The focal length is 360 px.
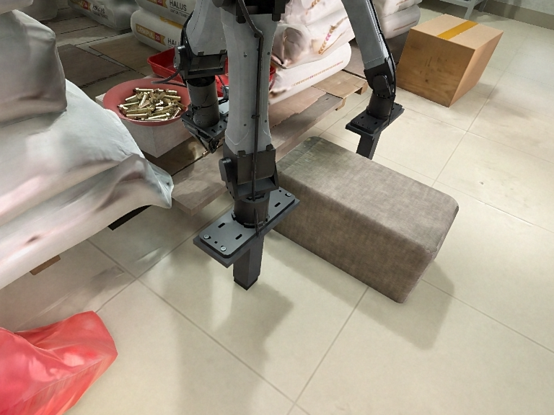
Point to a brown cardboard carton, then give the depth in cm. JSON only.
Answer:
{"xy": [457, 52], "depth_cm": 141.0}

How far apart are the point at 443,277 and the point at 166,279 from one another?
2.119 ft

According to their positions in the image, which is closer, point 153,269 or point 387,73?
point 153,269

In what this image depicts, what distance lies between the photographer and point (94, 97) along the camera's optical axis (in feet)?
3.784

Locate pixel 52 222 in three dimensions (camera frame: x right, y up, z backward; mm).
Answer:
(-394, -27, -633)

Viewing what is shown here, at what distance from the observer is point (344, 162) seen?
2.796ft

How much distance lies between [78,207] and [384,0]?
1.441 meters

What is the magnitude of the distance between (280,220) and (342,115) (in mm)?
844

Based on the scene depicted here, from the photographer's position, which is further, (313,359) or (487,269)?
(487,269)

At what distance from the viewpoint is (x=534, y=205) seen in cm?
110.6

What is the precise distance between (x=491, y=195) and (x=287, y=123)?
2.214 feet

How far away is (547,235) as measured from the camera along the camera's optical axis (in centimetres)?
101.4

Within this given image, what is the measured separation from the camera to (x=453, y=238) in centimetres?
96.6

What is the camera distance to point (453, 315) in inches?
31.22

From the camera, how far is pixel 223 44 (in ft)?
2.009

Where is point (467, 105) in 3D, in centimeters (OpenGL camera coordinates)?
(83.1, 44.5, -157.3)

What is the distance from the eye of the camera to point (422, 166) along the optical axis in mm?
1197

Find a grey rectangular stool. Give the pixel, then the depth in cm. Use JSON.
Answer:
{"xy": [402, 232], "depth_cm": 70.2}

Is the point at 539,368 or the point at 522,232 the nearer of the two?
the point at 539,368
